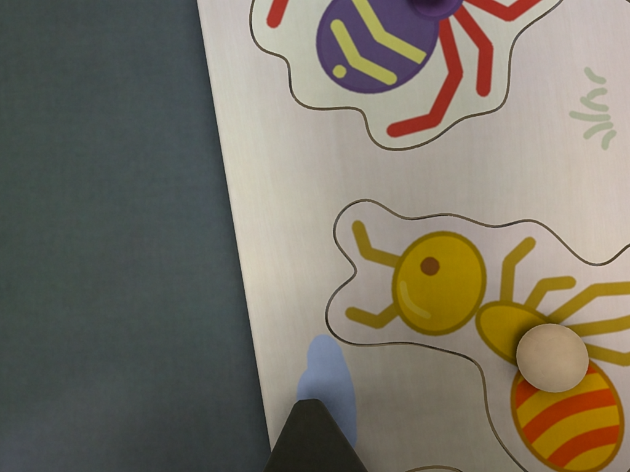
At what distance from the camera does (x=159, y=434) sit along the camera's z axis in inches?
5.05

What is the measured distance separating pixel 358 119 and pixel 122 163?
5.1cm

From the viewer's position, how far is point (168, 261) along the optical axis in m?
0.13

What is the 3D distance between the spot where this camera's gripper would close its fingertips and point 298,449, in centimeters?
2.6

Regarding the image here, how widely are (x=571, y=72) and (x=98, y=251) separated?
10.5 cm

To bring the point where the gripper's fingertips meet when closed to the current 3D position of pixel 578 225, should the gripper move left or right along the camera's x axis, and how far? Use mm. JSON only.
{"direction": "right", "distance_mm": 54}

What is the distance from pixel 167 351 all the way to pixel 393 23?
82 millimetres

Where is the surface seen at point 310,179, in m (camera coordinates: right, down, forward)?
(-0.001, -0.011, 0.126)

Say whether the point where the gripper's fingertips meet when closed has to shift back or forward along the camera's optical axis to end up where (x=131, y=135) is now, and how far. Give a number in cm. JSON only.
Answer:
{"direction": "forward", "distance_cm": 1.9}

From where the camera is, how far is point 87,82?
134mm

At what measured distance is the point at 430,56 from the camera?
12.9 cm

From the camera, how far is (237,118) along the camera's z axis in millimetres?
127

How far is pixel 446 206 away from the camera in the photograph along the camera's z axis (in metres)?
0.13

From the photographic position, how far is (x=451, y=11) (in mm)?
130

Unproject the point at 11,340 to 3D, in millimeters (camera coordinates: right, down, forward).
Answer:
(-63, 22, 129)

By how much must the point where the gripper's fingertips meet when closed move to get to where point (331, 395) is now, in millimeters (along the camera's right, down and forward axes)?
(4, -3, 9)

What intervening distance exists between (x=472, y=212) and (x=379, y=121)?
26 millimetres

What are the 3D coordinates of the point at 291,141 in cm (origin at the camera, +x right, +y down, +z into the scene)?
(-0.5, -1.9, 12.7)

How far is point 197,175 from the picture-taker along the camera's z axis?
13.3cm

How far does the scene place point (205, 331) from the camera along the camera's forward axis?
0.427ft

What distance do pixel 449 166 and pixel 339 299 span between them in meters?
0.04
